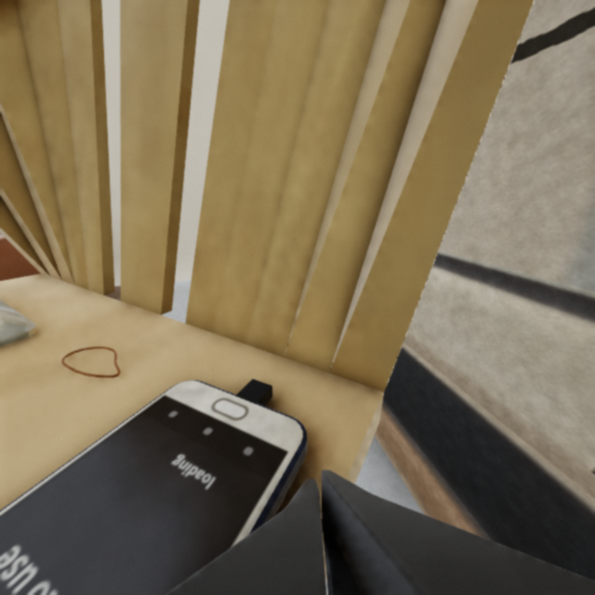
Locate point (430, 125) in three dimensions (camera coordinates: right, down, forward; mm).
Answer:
(42, -54, 84)

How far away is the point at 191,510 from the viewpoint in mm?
82

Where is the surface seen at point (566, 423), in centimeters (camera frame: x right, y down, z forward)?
(28.1, 13.2, 28.3)

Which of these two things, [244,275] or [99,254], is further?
[99,254]

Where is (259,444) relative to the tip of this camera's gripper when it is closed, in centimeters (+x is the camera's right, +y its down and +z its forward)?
(-2.1, -0.6, 1.9)

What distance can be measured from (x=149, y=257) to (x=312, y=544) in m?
0.250

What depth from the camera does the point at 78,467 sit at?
95 millimetres

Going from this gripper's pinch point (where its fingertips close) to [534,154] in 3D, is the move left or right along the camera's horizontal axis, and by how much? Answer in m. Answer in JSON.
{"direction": "right", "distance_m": 0.244}

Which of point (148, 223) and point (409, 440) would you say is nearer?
point (148, 223)

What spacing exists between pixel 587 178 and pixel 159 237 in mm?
387

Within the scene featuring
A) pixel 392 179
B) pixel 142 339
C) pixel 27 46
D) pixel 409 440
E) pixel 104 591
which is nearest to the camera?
pixel 104 591

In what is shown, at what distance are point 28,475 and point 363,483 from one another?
1.799ft

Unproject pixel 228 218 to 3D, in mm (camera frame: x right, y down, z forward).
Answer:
(-48, -55, 189)

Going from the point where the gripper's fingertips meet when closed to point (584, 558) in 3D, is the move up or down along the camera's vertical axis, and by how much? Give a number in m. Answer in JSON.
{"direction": "down", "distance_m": 0.192}

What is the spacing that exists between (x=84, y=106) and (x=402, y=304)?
365mm

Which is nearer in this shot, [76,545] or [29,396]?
[76,545]

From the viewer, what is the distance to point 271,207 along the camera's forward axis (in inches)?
6.61

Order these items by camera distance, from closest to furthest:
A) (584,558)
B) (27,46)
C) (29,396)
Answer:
1. (29,396)
2. (584,558)
3. (27,46)

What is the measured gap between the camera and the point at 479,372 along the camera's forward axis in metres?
0.379

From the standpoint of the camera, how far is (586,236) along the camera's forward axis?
0.252 m

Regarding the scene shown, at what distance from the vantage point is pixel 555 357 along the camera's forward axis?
0.286 metres

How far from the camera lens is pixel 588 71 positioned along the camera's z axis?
0.784 feet

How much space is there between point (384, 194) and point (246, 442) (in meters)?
0.116

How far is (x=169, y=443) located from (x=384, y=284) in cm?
10.7

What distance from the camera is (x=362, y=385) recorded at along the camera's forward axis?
14.7cm

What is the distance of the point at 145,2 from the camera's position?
0.746ft

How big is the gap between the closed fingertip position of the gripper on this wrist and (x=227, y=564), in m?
0.062
